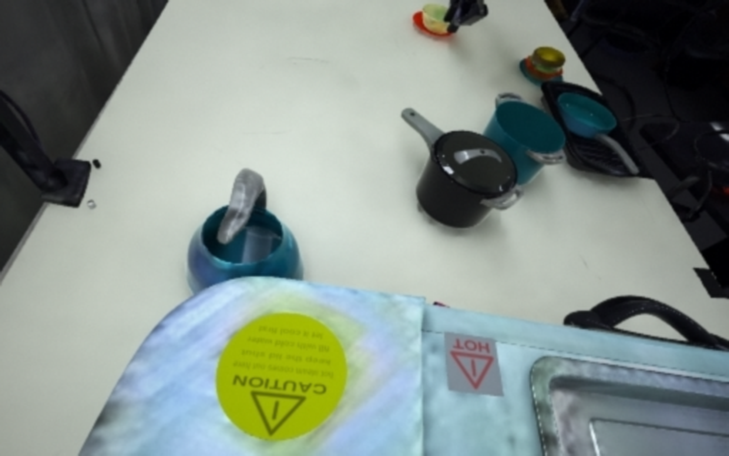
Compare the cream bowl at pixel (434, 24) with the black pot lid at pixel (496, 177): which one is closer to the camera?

the black pot lid

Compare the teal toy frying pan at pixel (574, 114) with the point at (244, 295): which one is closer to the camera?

the point at (244, 295)

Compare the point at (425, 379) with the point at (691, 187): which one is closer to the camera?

the point at (425, 379)

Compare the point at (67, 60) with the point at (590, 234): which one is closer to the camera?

the point at (590, 234)

